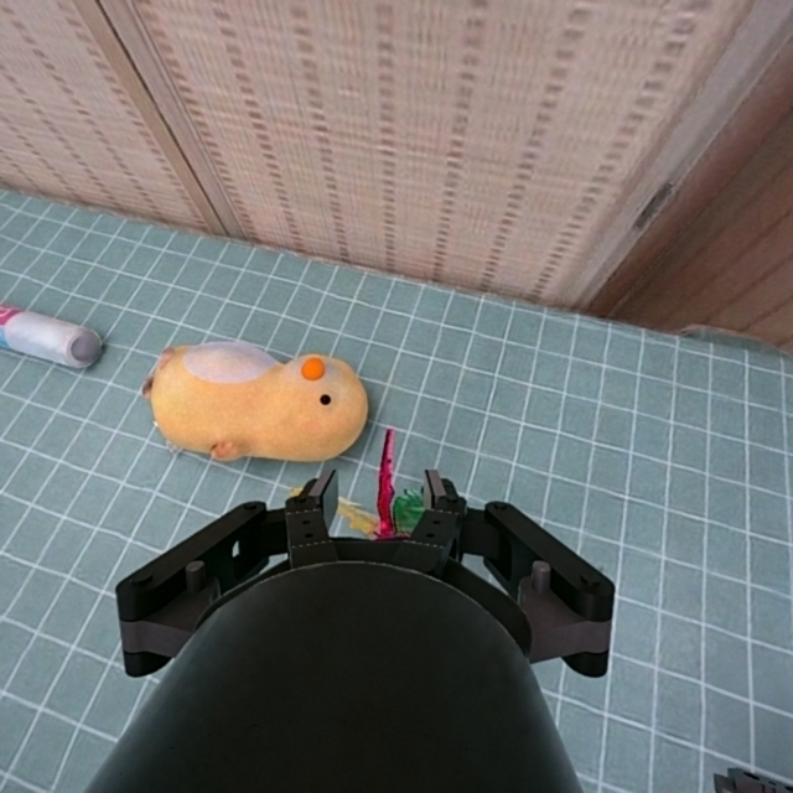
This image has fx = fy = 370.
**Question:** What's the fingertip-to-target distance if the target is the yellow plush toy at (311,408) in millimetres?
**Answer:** about 151 millimetres

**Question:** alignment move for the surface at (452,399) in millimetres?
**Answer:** 72 millimetres right; 12 millimetres up

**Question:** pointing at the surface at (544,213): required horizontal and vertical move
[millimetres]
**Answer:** 154 millimetres right; 201 millimetres up

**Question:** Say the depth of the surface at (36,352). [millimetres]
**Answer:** about 404 millimetres

